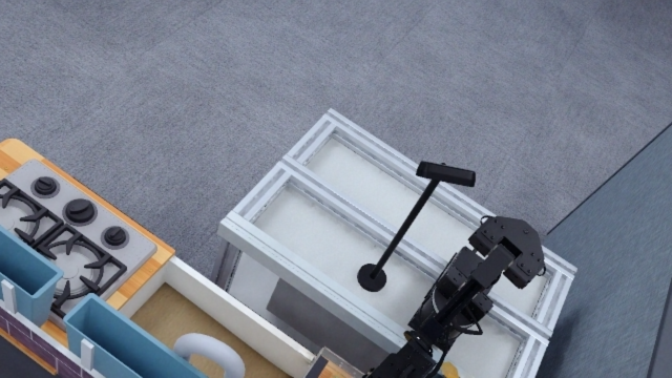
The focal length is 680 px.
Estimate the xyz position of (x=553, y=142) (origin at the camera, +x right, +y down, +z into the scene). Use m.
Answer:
(0.828, -0.178, 2.600)

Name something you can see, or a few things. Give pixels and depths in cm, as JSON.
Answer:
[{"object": "knob", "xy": [84, 208], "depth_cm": 119.7}, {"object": "tap spout", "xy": [210, 349], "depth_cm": 90.7}]

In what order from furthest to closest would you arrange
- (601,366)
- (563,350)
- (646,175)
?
(646,175)
(563,350)
(601,366)

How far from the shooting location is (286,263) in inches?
50.99

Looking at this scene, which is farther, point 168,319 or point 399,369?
point 168,319

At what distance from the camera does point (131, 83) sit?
7.088ft

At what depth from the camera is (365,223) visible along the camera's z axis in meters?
1.410

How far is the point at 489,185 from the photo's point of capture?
235.5 centimetres

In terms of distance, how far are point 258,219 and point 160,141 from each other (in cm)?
79.2

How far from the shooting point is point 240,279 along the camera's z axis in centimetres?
162.9

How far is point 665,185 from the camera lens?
1578 mm

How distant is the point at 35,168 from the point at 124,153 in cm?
75.3

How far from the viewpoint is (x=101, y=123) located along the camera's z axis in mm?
2031

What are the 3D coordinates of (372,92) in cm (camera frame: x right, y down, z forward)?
(13.1, -34.7, 246.8)

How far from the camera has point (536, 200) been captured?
7.803ft

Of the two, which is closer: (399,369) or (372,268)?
(399,369)

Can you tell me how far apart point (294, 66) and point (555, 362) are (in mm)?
1403

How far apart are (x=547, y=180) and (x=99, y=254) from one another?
5.737 ft
